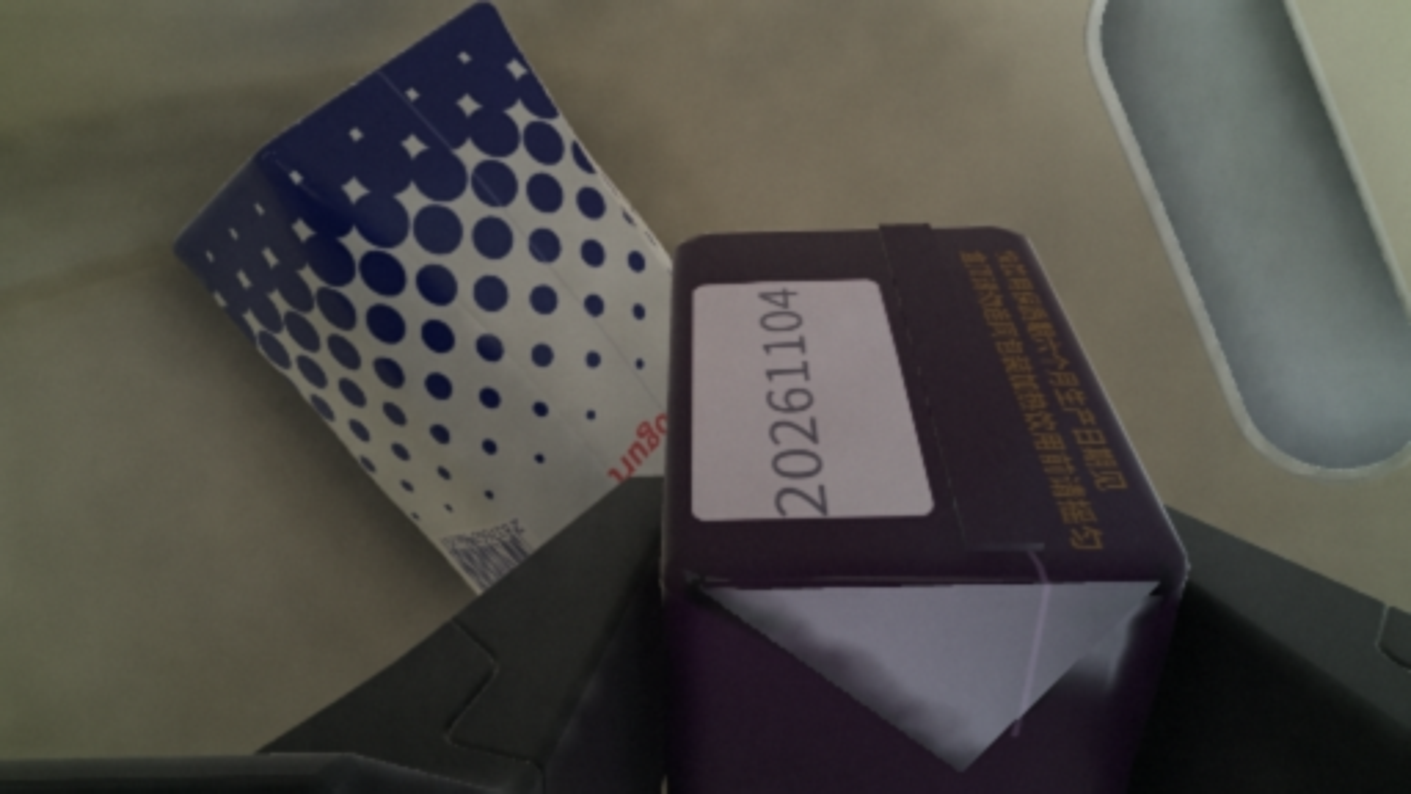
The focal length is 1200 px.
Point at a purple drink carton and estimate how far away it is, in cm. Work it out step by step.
Location: (850, 640)
Endpoints: (664, 508), (1162, 508)
Span in the image = 1162 − 664 = 498 px
Physical span ≈ 3.2 cm
Distance = focal length × physical span / span in the image = 1200 × 3.2 / 498 = 7.7 cm
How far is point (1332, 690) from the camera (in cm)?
6.4
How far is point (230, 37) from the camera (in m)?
0.16
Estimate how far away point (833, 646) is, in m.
0.07
